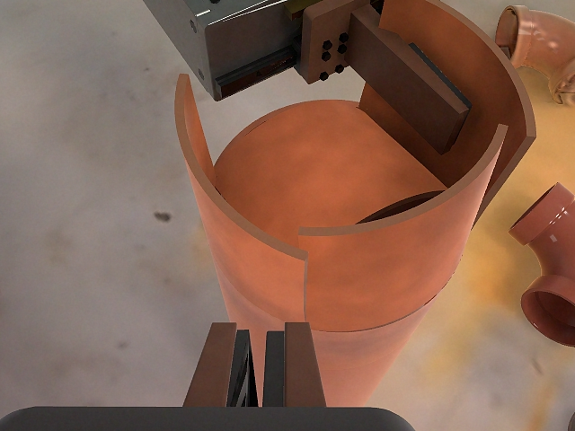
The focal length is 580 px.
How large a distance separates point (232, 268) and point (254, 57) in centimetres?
9.1

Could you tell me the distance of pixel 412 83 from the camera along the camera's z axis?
21.9 cm

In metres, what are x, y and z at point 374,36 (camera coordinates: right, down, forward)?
(0.033, -0.069, 0.223)

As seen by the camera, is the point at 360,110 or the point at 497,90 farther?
the point at 360,110

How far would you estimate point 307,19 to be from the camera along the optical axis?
22.1cm

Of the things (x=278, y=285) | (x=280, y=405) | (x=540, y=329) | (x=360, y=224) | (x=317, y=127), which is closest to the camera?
(x=280, y=405)

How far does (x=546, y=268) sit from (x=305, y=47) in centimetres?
38.8

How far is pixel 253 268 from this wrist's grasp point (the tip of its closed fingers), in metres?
0.082

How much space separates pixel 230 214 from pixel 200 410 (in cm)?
13.5

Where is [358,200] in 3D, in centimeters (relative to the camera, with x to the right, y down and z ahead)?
(2.6, -0.5, 21.6)

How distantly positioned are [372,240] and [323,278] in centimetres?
2.4

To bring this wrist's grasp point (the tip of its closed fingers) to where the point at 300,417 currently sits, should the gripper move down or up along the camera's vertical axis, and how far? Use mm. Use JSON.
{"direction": "up", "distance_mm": 20}

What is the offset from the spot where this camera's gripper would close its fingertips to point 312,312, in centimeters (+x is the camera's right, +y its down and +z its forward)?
(1.3, 0.3, 10.0)

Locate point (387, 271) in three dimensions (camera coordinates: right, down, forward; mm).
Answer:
(31, 18, 183)

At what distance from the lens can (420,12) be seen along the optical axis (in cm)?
20.9

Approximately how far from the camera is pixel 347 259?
172 mm

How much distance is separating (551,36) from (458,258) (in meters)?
0.518

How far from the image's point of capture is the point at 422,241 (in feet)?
0.581

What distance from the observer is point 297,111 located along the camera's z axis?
0.248m

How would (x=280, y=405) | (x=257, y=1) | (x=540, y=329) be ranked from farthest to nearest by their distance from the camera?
(x=540, y=329) → (x=257, y=1) → (x=280, y=405)

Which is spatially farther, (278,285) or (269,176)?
(269,176)

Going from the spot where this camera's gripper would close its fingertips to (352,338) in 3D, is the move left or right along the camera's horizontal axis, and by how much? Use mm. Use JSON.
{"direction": "right", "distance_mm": 29}

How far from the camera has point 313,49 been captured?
0.765ft

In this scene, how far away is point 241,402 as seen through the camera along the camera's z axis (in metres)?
0.082

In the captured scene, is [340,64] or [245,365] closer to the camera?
[245,365]

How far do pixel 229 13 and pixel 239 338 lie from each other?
15.2 cm

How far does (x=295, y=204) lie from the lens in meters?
0.222
